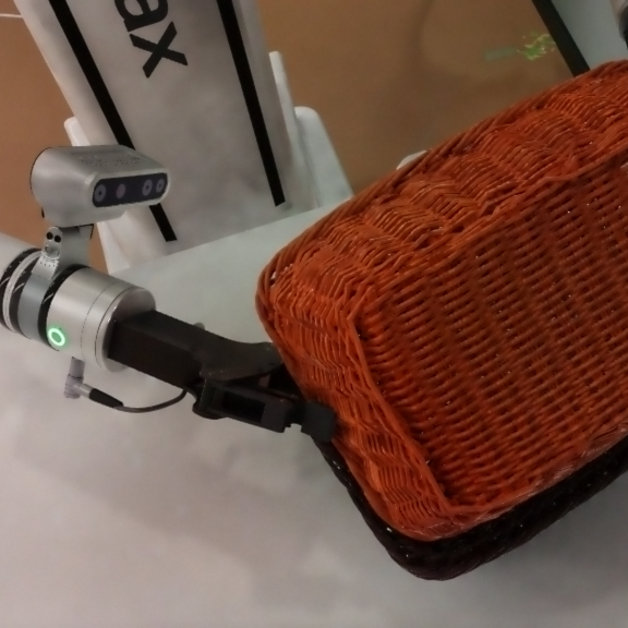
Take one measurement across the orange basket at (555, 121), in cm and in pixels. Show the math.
Actual size ≈ 19.6 cm
Edge pixels: (445, 140), (625, 435)
Size in the image = √((625 − 445)² + (435 − 140)²) = 346 px
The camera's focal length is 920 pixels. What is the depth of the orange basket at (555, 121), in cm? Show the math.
Distance = focal length × actual size ÷ size in the image = 920 × 19.6 ÷ 346 = 52.1 cm
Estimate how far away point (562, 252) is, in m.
0.48
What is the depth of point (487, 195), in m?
0.48
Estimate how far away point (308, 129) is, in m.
1.49
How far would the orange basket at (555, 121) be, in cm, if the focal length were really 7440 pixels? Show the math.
Distance = focal length × actual size ÷ size in the image = 7440 × 19.6 ÷ 346 = 421.5 cm
